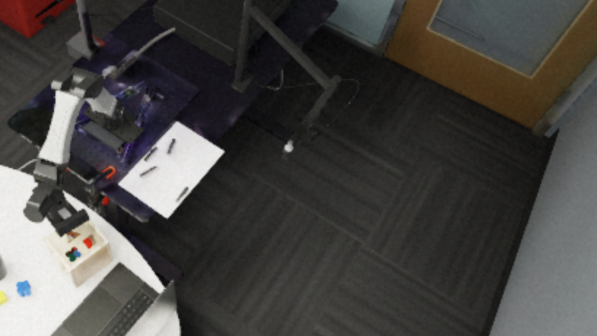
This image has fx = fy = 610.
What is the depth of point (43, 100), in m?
2.06
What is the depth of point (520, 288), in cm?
241.3
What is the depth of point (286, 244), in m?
2.73
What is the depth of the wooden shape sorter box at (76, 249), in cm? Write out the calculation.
Physical size ≈ 15.1 cm
Opposite edges: (58, 264), (100, 231)
Size in pixels = √((100 - 58)² + (264 - 231)²) = 53 px
Depth = focal length · physical size / size in pixels = 610 · 15.1 / 53 = 173.8 cm
